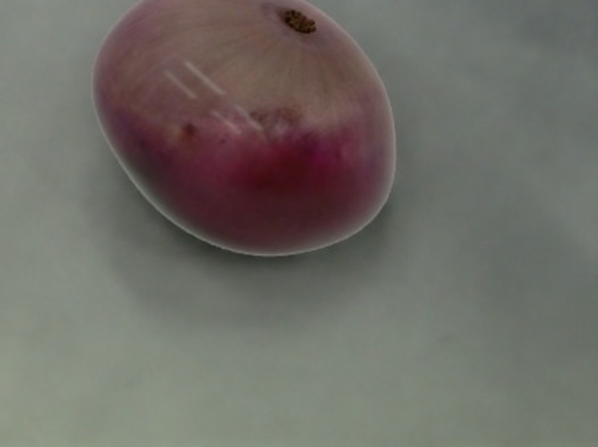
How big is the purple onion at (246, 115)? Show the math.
Real size ≈ 8.2 cm
Endpoints: (135, 4), (360, 229)
Size in pixels = √((360 − 135)² + (229 − 4)²) = 318 px
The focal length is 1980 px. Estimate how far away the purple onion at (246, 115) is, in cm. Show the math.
Depth = focal length × real size / size in pixels = 1980 × 8.2 / 318 = 51.1 cm
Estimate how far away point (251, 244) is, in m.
0.504
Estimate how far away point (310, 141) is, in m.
0.491
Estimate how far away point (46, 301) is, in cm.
52.6
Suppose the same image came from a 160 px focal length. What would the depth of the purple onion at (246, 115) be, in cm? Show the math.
Depth = focal length × real size / size in pixels = 160 × 8.2 / 318 = 4.1 cm
